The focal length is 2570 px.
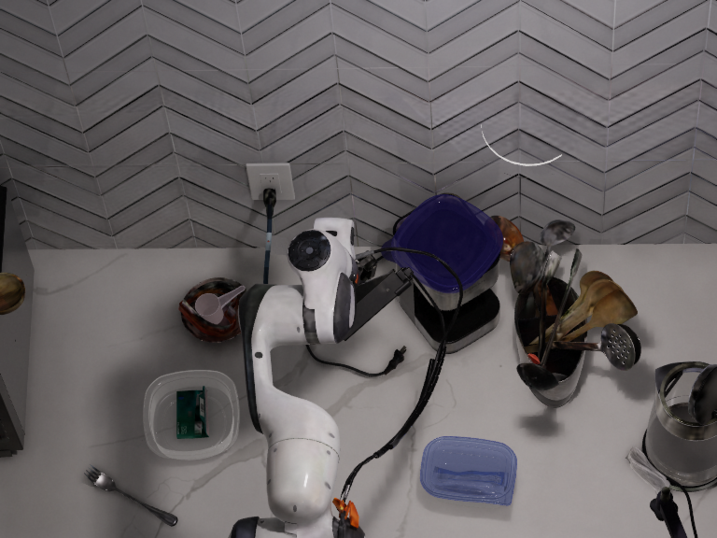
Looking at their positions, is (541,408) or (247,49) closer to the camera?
(247,49)

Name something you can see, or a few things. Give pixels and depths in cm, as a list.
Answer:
- flat wooden turner [604, 309]: 439.1 cm
- steel skimmer [614, 357]: 437.2 cm
- clear container [223, 428]: 456.5 cm
- blue lid [485, 463]: 442.6 cm
- measuring scoop [204, 306]: 467.2 cm

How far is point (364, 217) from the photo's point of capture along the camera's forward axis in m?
4.634

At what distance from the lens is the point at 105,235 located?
4714 millimetres

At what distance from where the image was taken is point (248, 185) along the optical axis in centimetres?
454.4

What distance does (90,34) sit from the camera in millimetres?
4135

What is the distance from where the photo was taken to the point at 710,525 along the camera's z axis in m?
4.425

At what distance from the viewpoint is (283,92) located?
14.031 feet

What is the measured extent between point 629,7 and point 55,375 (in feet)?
4.239

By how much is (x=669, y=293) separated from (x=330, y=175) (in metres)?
0.662

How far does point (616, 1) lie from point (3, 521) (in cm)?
142.5

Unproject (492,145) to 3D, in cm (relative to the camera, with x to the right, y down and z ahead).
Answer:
(23.0, -21.2, 440.8)

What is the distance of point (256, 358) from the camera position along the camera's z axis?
157.90 inches

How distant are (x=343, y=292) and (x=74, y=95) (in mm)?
615

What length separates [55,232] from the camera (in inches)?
185.26

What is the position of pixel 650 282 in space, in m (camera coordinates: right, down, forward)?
(0.530, 0.025, 4.660)

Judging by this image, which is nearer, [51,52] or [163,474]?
[51,52]
